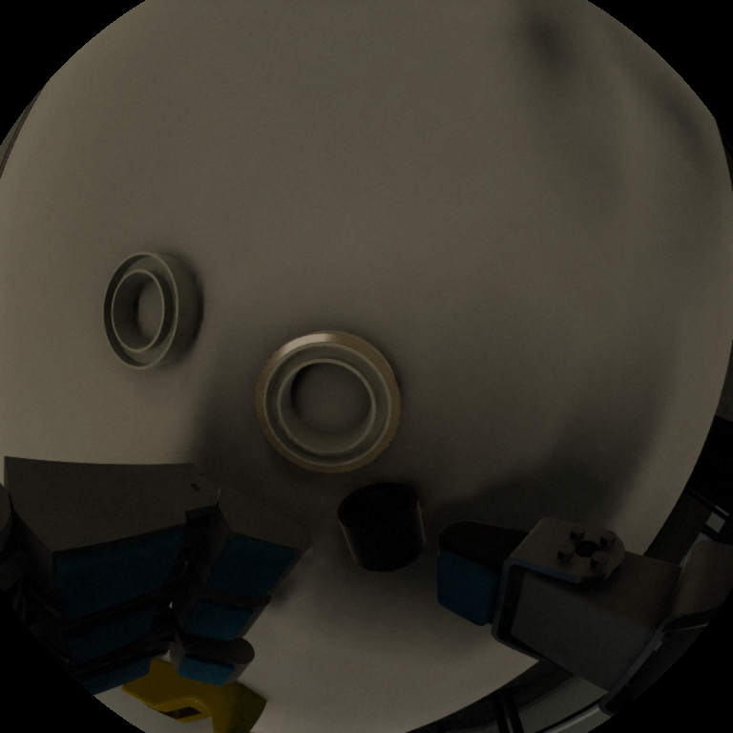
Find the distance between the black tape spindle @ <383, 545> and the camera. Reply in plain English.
0.07 m from the camera.

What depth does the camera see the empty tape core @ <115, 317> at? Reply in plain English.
0.08 m.

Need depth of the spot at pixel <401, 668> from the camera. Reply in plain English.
0.12 m from the camera.

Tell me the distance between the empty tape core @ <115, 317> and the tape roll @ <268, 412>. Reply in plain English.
Estimated: 0.07 m.

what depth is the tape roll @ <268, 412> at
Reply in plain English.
0.08 m from the camera.

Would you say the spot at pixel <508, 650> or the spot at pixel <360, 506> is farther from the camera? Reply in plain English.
The spot at pixel <508, 650> is further away.

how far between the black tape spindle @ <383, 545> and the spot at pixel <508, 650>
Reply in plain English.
Best guess: 0.19 m.

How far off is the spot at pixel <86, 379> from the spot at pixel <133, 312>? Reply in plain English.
Best guess: 0.05 m.

